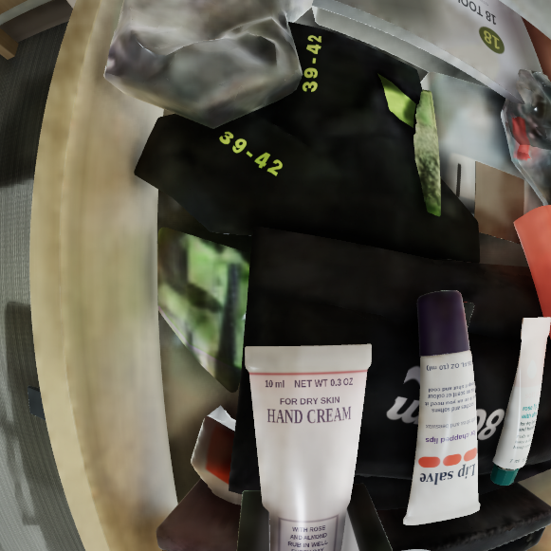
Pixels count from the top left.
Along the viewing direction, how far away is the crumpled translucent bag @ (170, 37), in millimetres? 83 mm
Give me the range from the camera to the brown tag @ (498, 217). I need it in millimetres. 139 mm
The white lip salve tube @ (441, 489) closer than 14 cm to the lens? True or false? true
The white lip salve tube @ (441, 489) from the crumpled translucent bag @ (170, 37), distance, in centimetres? 17.1 cm
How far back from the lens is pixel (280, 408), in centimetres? 7.2 cm
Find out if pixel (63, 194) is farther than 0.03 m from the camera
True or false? true
